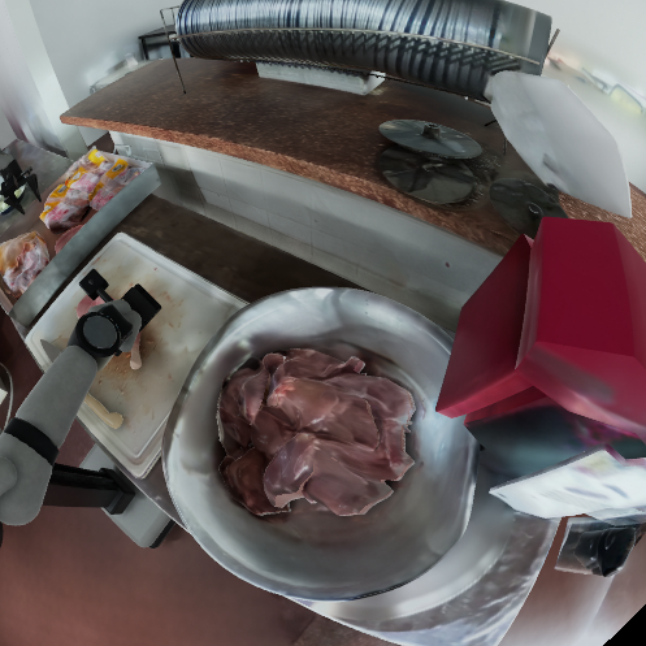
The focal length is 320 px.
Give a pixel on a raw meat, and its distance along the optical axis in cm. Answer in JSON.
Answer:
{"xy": [239, 481], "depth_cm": 44.0}

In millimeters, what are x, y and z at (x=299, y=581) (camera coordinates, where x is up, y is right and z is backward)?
(-355, -24, -342)

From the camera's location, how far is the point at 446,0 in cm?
29.2

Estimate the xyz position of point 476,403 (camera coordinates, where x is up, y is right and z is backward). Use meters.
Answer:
(-0.084, 0.155, -0.296)

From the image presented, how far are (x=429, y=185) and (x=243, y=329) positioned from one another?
0.371 m

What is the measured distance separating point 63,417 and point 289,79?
2.807 feet

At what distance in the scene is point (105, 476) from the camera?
0.944 metres

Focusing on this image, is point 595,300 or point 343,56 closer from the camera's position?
point 595,300

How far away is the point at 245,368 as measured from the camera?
0.532 m

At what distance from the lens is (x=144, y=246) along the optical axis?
2.324 feet

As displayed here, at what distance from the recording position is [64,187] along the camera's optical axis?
78.8 centimetres

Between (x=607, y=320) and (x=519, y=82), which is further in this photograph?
(x=519, y=82)

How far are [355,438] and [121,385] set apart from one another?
45.2cm

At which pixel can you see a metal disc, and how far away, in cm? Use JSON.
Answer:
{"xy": [415, 139], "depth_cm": 46.8}

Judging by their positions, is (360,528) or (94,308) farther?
(360,528)

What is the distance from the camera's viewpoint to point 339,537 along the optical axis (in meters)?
0.437

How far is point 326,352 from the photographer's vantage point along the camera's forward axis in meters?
0.594

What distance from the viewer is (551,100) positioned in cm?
31.6

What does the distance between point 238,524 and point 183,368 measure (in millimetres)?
301
